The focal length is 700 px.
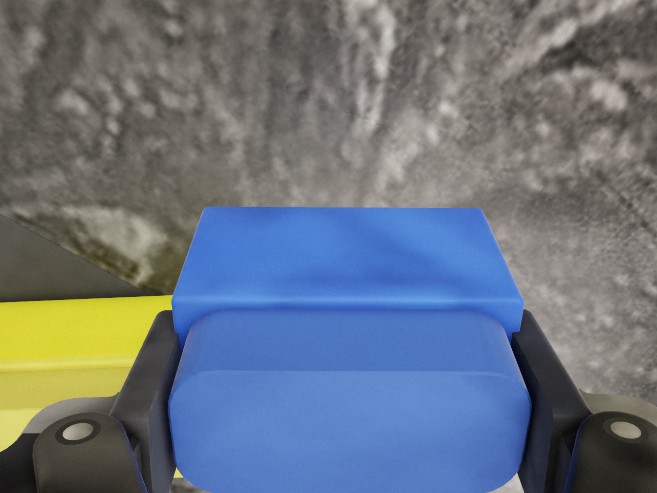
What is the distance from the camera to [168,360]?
0.118 m

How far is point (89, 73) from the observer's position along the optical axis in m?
0.206

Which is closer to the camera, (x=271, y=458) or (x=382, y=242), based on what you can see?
(x=271, y=458)

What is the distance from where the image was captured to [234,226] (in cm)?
14.8

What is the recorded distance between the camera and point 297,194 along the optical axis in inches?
8.85

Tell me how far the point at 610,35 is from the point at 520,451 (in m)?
0.140

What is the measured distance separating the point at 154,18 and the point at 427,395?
0.141 m

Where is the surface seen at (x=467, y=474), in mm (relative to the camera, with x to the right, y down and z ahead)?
(24, 39, 119)

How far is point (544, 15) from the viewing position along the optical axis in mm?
202

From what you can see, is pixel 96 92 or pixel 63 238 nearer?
pixel 96 92

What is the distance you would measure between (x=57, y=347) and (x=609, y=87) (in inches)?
7.25

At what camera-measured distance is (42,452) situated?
0.092m

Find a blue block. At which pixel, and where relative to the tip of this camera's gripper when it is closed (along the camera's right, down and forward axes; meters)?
[387, 354], offset (0.006, -0.003, -0.034)

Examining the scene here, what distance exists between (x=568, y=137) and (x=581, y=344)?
0.079 m

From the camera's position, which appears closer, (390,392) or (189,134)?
(390,392)

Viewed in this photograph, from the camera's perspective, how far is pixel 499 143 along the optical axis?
0.717ft

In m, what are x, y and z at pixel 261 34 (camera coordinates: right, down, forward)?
(-0.019, -0.061, 0.203)

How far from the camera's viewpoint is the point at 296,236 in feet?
0.472
